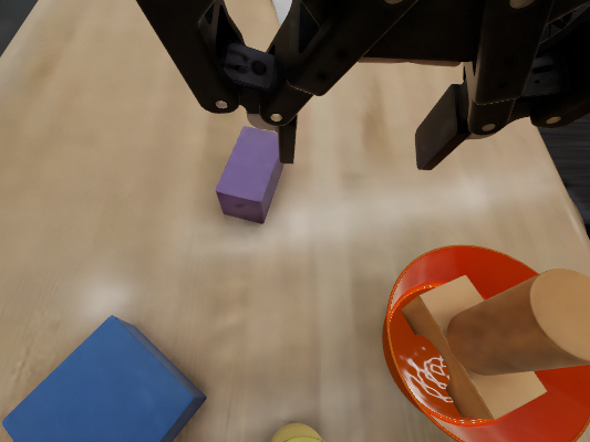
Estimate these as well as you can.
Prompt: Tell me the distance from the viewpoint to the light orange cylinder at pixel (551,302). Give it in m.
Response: 0.138

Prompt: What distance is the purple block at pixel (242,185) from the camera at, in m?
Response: 0.255

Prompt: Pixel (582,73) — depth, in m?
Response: 0.108

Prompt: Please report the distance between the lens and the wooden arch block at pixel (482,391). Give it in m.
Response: 0.190

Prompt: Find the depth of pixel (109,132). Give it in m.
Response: 0.324

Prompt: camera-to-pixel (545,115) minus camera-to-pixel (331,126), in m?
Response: -0.229

